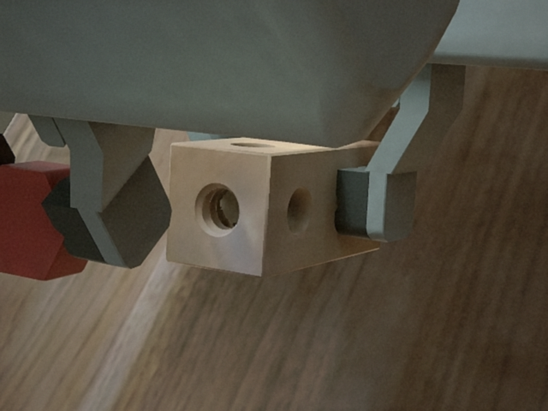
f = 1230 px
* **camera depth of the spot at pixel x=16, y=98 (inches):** 7.8
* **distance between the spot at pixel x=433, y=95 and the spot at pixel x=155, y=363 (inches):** 6.6
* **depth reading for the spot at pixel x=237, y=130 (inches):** 7.0
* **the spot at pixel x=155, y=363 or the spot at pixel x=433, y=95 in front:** spot at pixel x=433, y=95
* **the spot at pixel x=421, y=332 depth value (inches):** 15.5
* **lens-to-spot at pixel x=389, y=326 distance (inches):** 15.7
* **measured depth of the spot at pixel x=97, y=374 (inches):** 17.1
